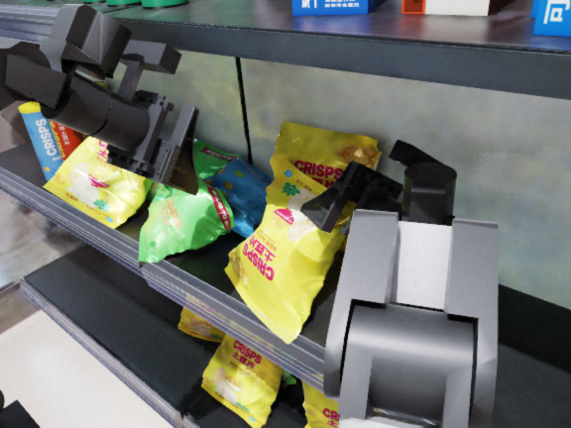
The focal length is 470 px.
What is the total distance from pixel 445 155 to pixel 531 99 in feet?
0.471

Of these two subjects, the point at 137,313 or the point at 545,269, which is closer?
the point at 545,269

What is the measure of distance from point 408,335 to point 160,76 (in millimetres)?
984

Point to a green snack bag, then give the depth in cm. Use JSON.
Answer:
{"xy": [165, 221], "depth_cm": 87.9}

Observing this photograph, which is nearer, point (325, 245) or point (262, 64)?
point (325, 245)

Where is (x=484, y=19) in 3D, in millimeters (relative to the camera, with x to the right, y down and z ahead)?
(177, -173, 425)

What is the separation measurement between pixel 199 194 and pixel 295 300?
0.995 ft

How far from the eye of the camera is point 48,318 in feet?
5.590

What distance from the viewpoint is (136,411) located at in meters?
1.343

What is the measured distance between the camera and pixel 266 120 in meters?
0.933

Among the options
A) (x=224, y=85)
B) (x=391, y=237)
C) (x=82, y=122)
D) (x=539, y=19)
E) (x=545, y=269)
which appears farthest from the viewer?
(x=224, y=85)

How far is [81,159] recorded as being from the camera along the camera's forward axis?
1.003 m

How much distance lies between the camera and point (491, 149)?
2.198ft

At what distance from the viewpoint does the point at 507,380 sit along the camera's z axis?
0.604 meters

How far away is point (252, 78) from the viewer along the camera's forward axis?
906 millimetres

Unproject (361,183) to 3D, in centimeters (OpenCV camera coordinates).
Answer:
(10.1, -4.0, 63.1)

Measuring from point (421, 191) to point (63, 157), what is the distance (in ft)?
3.067

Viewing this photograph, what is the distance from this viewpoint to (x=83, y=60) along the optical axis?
0.473 meters
